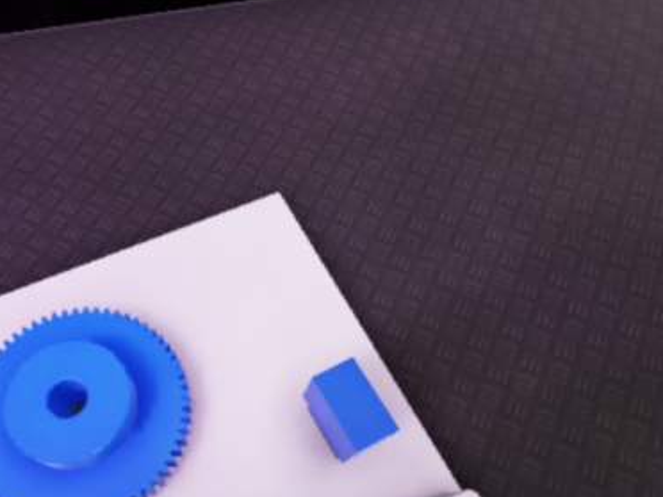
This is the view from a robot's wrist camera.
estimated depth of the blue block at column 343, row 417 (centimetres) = 12.4
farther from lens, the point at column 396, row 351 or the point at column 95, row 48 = point at column 95, row 48
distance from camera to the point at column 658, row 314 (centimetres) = 19.9
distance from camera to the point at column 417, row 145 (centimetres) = 22.3
